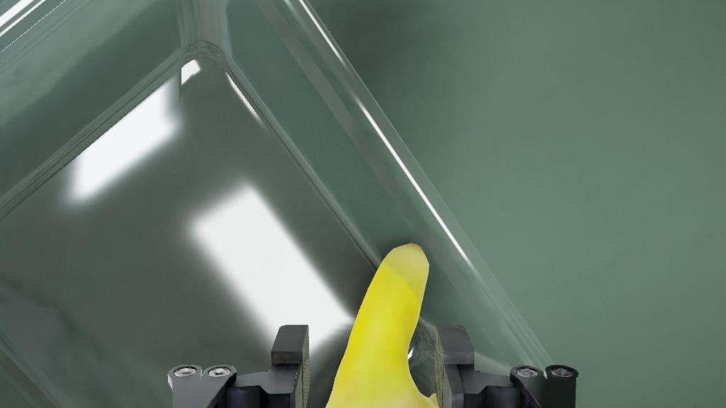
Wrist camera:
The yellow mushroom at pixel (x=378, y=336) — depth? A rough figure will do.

Approximately 18 cm

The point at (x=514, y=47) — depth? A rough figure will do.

Approximately 20 cm

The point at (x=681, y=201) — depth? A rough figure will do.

Approximately 22 cm

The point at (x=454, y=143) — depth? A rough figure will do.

Approximately 20 cm

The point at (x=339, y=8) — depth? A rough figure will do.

Approximately 18 cm

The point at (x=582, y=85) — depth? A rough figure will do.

Approximately 20 cm

